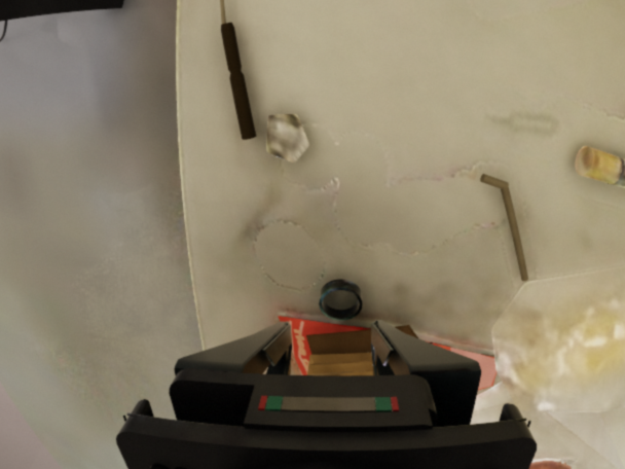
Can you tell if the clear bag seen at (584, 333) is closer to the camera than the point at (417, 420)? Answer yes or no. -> No.
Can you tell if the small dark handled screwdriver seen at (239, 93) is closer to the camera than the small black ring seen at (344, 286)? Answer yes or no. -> Yes.
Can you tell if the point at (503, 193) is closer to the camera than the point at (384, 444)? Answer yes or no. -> No.
